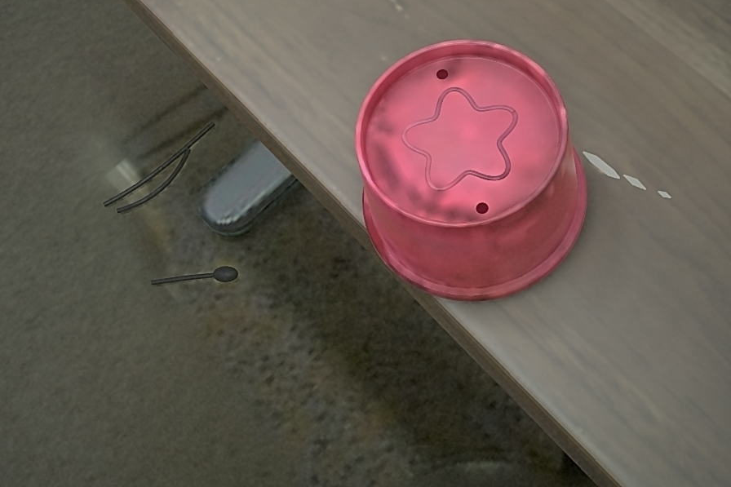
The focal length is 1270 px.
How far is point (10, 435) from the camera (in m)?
1.328
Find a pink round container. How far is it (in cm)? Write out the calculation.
Pixel: (459, 226)
Opposite edges: (436, 44), (499, 297)
Apparent span = √((499 - 436)² + (297 - 44)²) = 261 px
True span ≈ 7.6 cm
Distance = focal length · true span / apparent span = 1270 · 7.6 / 261 = 37.0 cm
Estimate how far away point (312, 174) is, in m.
0.404
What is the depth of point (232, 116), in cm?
144.8
